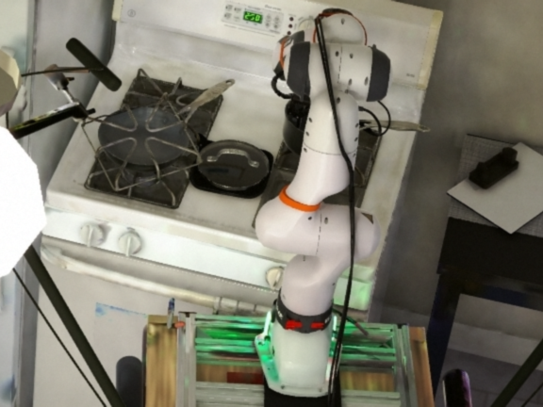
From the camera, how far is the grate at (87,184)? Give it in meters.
4.69m
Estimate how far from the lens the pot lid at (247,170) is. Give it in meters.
4.76m
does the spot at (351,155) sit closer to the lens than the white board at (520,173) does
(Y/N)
Y
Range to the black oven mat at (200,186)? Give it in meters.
4.73m
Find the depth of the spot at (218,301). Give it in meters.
4.64m
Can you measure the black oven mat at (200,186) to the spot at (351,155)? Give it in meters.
0.66m
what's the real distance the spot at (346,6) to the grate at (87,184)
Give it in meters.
0.74m
